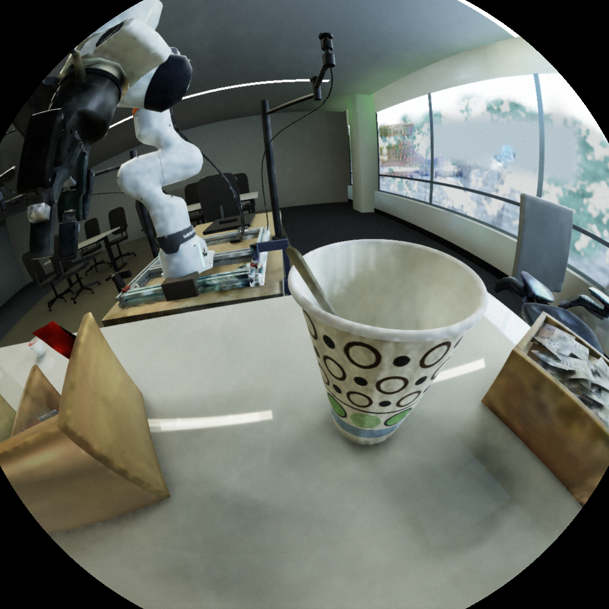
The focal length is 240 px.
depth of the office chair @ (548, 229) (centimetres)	75.7
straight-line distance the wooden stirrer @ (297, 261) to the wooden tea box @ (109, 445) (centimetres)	12.8
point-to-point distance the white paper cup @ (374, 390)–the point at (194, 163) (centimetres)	68.9
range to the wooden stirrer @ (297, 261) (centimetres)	6.8
